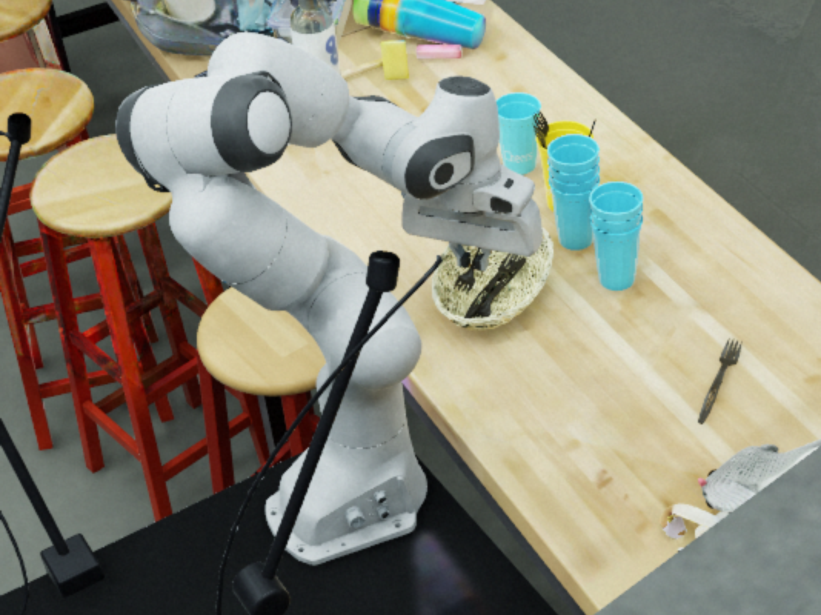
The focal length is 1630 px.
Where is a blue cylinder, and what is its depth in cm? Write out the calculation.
Location: (463, 31)
Edge pixels: (396, 7), (484, 36)
Span in the image = √((484 - 396)² + (36 - 7)²) = 93 px
True span ≈ 16.3 cm
Depth = focal length · true span / span in the image = 1630 · 16.3 / 93 = 285.7 cm
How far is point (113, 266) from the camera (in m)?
2.944
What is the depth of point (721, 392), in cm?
221.8
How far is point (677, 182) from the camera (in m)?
2.577
